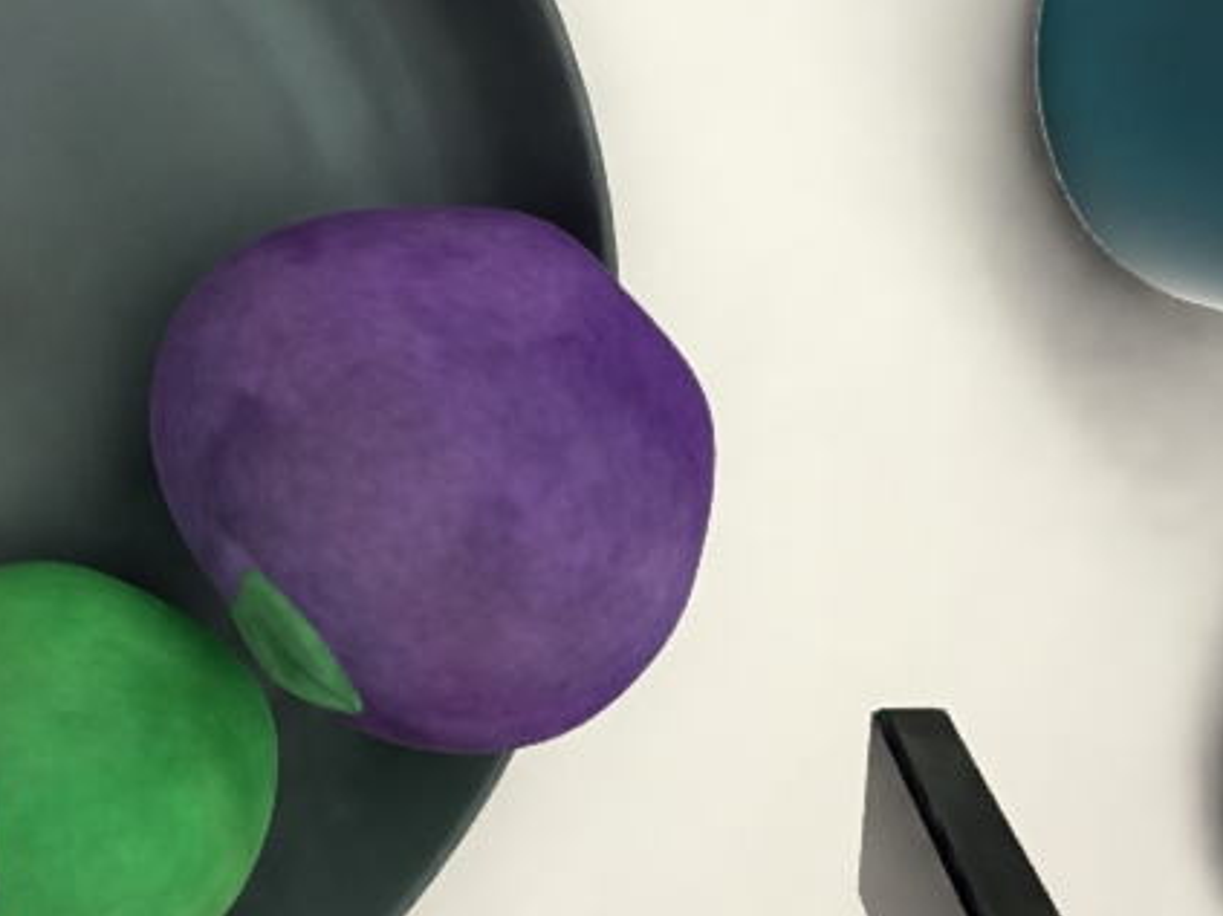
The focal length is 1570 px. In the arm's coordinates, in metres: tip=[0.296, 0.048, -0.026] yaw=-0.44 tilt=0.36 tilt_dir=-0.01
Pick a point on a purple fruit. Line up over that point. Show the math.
Purple fruit: pixel (510, 562)
Where the gripper would land: (355, 628)
Gap right in the image ~ 0.017 m
Gap up in the image ~ 0.008 m
Image right, in the arm's axes = (cos(yaw), sin(yaw)) = (cos(-0.44), sin(-0.44)) = (0.905, -0.426)
Image up, in the arm's axes = (-sin(yaw), cos(yaw)) = (0.426, 0.905)
Move = gap right * image right + gap up * image up = 0.017 * (0.905, -0.426) + 0.008 * (0.426, 0.905) = (0.019, 0.000) m
Target = tip + move = (0.296, 0.048) + (0.019, 0.000) = (0.315, 0.048) m
Distance to move = sqrt(0.019**2 + 0.000**2) = 0.019 m
Lined up before the move (within 0.02 m)? 0.019 < 0.02, so yes
